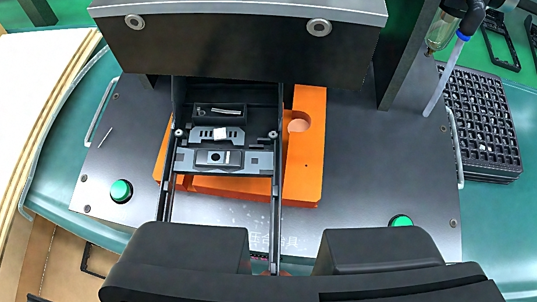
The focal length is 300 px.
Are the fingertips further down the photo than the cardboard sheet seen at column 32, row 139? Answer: Yes
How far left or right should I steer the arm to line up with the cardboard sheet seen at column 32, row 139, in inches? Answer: Left by 13.2 inches
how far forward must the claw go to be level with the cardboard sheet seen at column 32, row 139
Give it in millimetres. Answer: 188 millimetres
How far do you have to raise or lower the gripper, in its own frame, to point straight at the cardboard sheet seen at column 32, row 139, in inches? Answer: Down by 0.6 inches
